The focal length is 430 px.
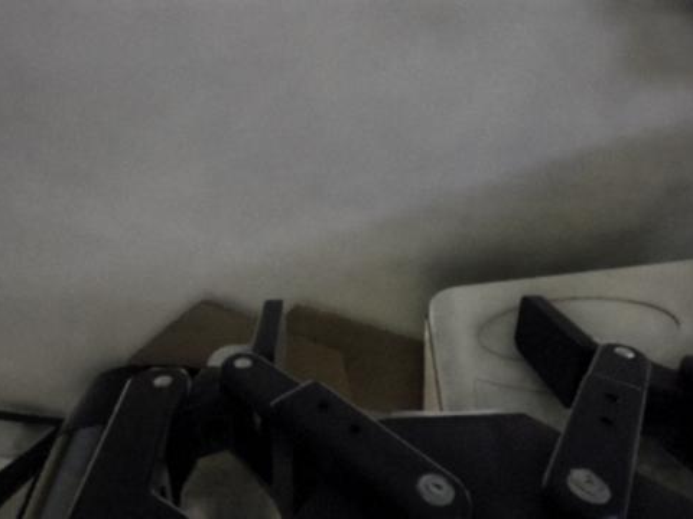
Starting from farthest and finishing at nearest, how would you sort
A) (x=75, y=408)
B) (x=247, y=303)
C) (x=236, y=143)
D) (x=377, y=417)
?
(x=377, y=417), (x=75, y=408), (x=247, y=303), (x=236, y=143)

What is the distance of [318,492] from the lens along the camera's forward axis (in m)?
0.078

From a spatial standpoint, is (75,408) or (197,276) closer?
(197,276)

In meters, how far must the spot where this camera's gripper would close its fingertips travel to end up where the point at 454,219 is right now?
0.044

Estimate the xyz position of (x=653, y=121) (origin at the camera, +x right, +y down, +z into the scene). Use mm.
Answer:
(103, -46, 147)

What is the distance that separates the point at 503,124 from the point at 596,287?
7.6 centimetres

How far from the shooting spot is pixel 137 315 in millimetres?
242

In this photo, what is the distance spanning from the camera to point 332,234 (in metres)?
0.190

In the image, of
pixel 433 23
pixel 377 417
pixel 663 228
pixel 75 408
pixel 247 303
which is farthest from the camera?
pixel 377 417

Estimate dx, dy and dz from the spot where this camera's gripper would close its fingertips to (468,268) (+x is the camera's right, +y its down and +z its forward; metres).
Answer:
(0.039, -0.013, 0.038)

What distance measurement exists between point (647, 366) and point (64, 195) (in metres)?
0.207

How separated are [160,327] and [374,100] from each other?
0.187 metres

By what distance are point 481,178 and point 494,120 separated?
0.082 feet

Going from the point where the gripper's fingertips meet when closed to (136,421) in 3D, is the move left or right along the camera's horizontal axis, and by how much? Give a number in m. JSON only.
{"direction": "left", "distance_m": 0.063}

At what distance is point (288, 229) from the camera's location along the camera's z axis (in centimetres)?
18.8

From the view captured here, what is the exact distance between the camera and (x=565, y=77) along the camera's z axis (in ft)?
0.443

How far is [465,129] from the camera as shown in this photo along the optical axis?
0.490 ft

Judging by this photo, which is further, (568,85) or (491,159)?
(491,159)

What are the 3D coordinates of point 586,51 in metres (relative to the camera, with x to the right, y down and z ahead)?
(0.071, -0.061, 0.129)

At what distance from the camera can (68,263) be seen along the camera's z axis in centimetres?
20.6

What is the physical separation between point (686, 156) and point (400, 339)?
158 mm

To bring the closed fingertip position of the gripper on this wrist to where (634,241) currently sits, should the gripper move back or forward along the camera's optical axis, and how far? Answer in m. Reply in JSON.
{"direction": "forward", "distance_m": 0.022}

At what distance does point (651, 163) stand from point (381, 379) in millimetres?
203

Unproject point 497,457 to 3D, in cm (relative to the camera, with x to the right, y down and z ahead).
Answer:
(2.9, 3.9, 8.5)

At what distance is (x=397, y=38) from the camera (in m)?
0.126

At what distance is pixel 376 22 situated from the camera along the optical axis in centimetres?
12.2

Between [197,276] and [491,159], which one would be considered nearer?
[491,159]
